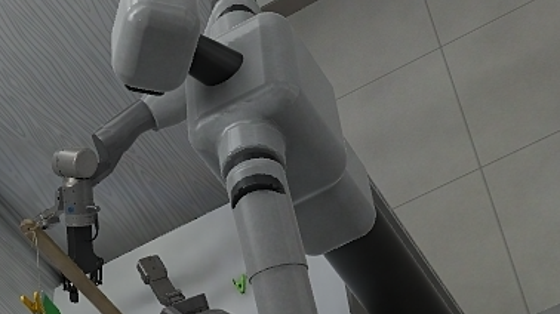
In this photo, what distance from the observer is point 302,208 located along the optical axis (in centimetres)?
213.0

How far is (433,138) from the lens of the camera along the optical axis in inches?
148.72

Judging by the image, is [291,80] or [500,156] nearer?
[291,80]

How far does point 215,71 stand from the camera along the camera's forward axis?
6.595 feet

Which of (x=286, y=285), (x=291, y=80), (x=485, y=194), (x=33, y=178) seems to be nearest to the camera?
(x=286, y=285)

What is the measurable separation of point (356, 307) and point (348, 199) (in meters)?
1.05

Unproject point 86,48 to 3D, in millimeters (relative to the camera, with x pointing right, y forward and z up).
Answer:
(-393, 2607, 221)

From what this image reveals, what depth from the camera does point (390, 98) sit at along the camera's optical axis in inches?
157.85

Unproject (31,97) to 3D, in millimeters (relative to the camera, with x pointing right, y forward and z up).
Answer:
(-518, 2669, 126)

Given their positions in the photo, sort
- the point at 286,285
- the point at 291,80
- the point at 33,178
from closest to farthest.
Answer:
the point at 286,285 < the point at 291,80 < the point at 33,178

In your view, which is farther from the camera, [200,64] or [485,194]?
[485,194]

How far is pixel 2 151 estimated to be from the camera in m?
2.75

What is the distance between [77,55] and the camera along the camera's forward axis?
261.6 centimetres

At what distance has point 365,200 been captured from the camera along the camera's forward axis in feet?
7.11

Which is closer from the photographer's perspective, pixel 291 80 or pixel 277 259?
pixel 277 259

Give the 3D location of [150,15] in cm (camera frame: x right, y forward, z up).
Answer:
(-19.1, 189.2, 20.8)

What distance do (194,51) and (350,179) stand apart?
0.36m

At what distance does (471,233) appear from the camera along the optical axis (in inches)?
135.25

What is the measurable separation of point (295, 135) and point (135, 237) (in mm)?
1044

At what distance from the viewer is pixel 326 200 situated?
2124mm

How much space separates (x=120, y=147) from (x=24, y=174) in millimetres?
450

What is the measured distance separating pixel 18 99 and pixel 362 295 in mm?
861

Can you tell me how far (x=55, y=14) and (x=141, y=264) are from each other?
2.045ft
